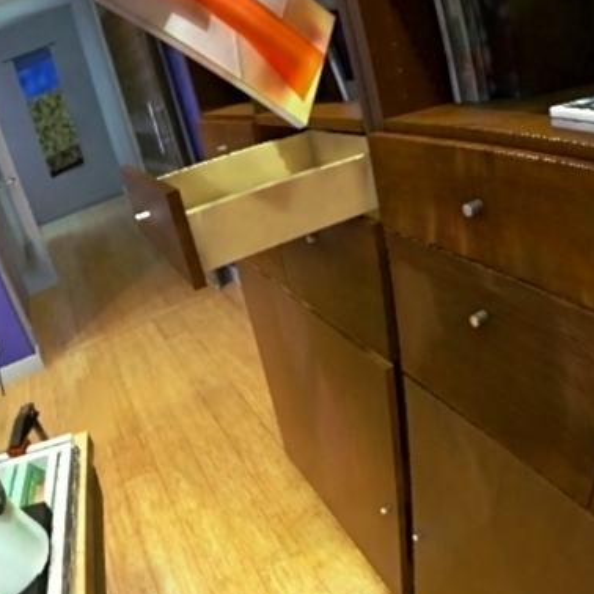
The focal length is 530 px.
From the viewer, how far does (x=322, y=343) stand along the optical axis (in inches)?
39.17

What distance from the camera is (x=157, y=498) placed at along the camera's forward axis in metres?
1.596

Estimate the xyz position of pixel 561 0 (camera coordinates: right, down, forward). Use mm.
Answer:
(367, -395, 582)

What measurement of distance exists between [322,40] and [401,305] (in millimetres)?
355

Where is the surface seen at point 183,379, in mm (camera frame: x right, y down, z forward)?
(-487, 355, 2222)

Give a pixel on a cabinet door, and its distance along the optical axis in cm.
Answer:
[332, 370], 99.9 cm

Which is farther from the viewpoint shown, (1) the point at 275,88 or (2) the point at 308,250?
(2) the point at 308,250

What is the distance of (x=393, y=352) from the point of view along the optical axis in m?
0.785

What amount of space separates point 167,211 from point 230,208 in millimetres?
79

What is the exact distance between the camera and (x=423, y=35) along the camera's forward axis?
59.8 centimetres

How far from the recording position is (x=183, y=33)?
395mm

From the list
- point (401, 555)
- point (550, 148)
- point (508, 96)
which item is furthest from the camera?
point (401, 555)

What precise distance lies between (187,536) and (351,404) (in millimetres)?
804

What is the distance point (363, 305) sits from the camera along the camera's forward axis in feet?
2.631

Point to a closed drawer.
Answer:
(566, 219)

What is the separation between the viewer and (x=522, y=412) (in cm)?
54.0

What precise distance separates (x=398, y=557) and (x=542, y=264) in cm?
80.3

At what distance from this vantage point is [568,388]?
0.463m

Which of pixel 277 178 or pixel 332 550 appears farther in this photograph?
pixel 332 550
